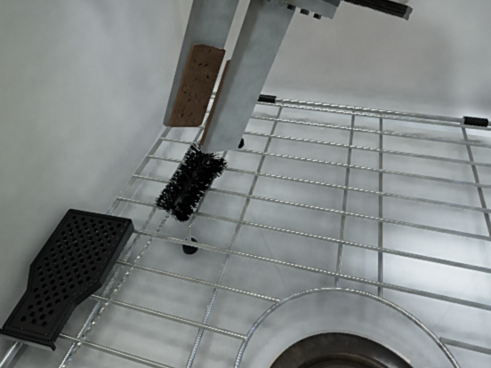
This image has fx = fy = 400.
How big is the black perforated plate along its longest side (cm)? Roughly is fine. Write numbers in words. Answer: Nine centimetres.
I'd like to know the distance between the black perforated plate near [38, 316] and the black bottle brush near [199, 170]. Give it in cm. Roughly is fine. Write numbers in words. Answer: Fourteen centimetres.
